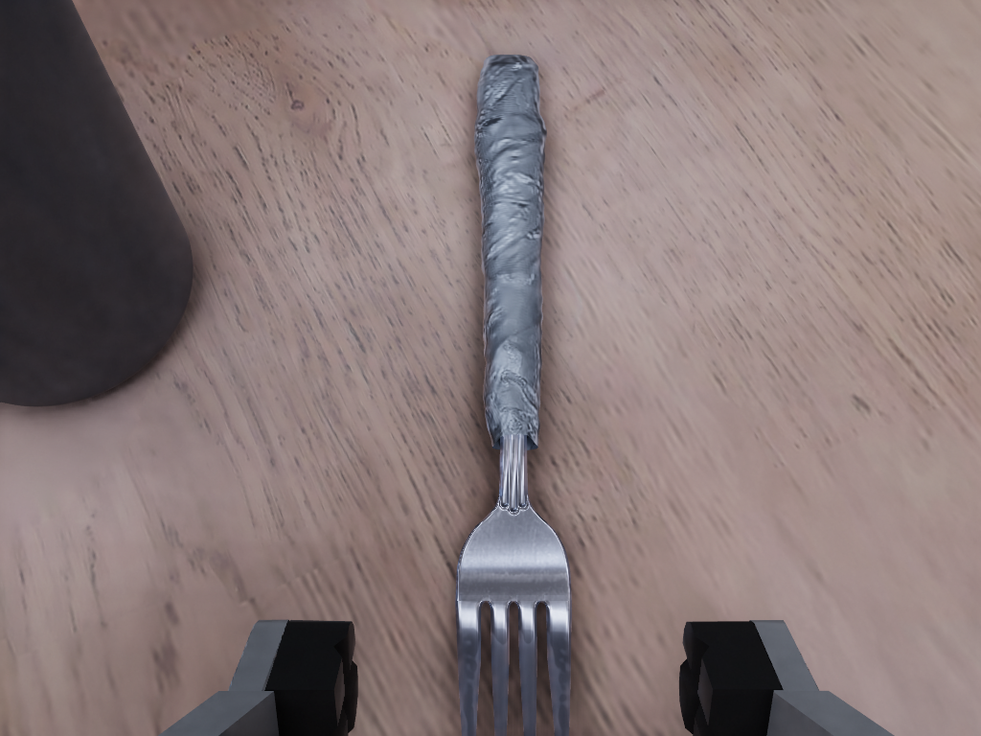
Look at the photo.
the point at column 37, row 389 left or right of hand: left
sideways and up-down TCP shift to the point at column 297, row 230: 2 inches to the left; 2 inches up
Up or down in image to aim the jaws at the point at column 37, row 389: up
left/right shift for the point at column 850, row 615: 3 inches to the right
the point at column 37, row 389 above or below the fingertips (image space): above
